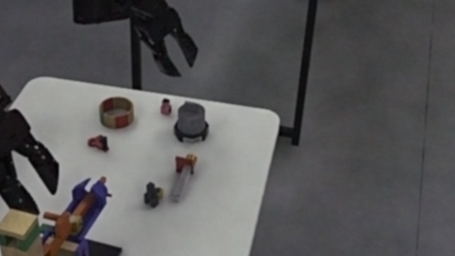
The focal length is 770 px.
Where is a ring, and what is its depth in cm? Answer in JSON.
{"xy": [122, 101], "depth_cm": 174.2}
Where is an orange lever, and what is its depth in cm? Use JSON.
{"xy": [63, 229], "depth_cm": 128.5}
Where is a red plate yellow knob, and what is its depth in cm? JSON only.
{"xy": [186, 166], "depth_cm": 158.4}
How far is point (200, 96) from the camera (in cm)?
308.4
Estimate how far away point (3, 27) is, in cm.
331.0
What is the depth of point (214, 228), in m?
1.495
